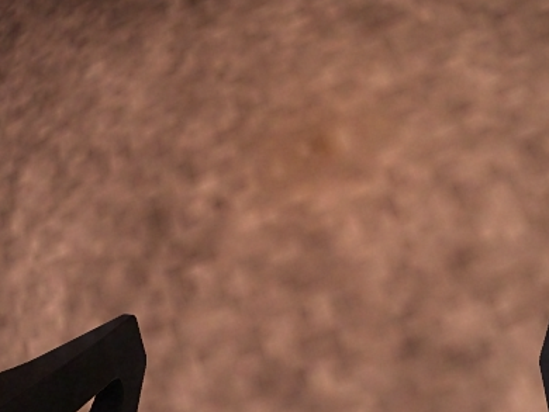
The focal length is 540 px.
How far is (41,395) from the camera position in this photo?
76mm

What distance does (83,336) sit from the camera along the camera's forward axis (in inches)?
3.84

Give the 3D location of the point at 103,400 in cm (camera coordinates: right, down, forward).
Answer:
(-3.6, 4.0, 10.4)

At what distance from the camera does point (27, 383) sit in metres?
0.075

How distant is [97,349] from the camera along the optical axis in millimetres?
95

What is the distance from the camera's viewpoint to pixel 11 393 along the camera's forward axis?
0.071 m

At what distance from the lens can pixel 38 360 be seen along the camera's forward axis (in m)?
0.084

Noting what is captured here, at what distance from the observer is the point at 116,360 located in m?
0.103

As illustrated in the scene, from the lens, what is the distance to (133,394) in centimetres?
11.0

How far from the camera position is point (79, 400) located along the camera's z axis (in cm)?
8.7

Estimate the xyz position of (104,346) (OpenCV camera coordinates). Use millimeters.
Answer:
(-32, 27, 98)

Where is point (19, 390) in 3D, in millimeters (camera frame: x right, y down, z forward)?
(-38, 28, 72)
